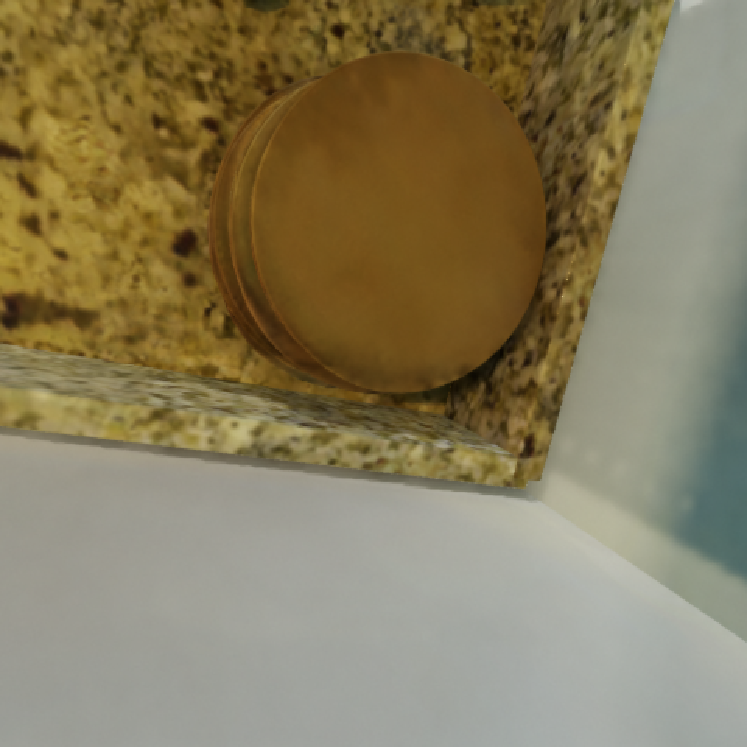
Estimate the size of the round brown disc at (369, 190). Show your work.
Real size ~ 17.5 cm
Endpoints: (288, 110), (512, 333)
Apparent size = sqrt((512 - 288)**2 + (333 - 110)**2) = 316 px
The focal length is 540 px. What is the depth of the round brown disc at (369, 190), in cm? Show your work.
Depth = focal length * real size / apparent size = 540 * 17.5 / 316 = 29.9 cm
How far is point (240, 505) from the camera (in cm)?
22.7
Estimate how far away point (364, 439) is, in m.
0.291
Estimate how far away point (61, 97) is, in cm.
30.8
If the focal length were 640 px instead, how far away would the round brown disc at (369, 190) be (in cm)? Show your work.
Depth = focal length * real size / apparent size = 640 * 17.5 / 316 = 35.4 cm
